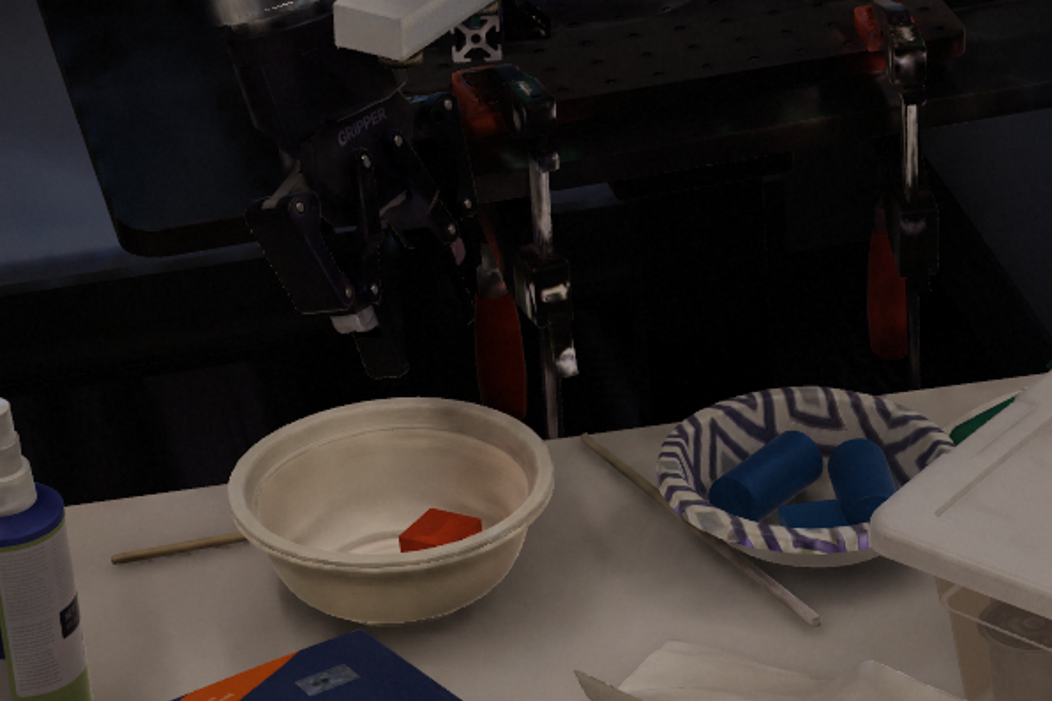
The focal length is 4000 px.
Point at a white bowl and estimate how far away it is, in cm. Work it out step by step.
Position in the image: (484, 468)
Edge pixels: (231, 512), (541, 512)
Apparent span = 541 - 231 = 310 px
True span ≈ 14.6 cm
Depth = focal length × true span / apparent span = 4000 × 14.6 / 310 = 188.4 cm
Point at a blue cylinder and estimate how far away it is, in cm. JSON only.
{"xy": [754, 482], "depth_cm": 193.9}
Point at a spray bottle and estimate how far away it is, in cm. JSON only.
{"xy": [20, 594], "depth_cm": 172.8}
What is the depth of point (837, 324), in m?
3.733
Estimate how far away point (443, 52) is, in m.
2.081
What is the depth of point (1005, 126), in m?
3.517
